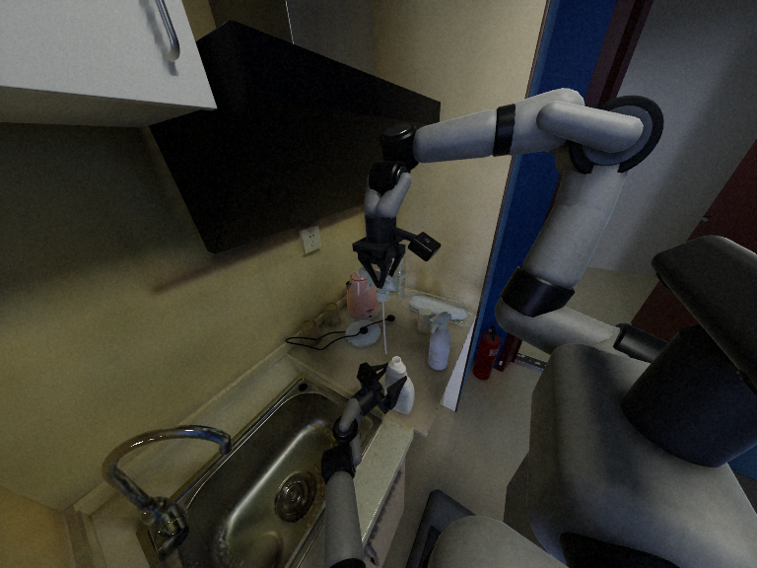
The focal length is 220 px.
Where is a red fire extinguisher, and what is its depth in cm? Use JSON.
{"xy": [481, 366], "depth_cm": 161.2}
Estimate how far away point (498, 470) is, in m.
1.20
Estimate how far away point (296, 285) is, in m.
0.89
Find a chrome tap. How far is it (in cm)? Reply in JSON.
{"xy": [169, 511], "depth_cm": 47.0}
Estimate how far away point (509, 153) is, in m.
0.34
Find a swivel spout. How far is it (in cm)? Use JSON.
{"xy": [198, 431], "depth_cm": 38.5}
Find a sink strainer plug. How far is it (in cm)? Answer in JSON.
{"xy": [293, 497], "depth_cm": 65.9}
